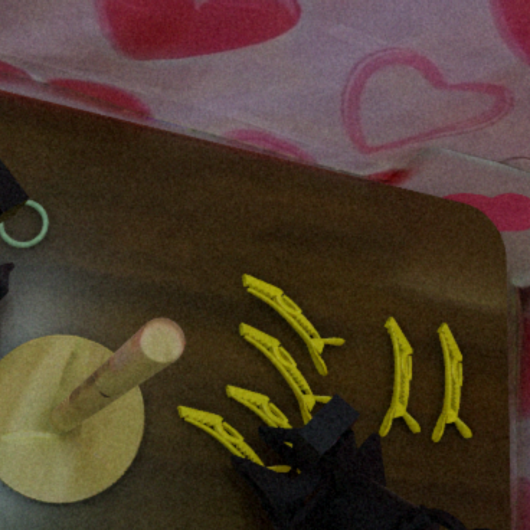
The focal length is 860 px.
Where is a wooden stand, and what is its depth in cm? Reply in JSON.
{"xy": [82, 439], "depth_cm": 69.4}
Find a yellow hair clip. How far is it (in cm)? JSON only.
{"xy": [249, 399], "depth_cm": 74.8}
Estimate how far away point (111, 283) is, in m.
0.744
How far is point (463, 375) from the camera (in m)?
0.838
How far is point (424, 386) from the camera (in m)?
0.821
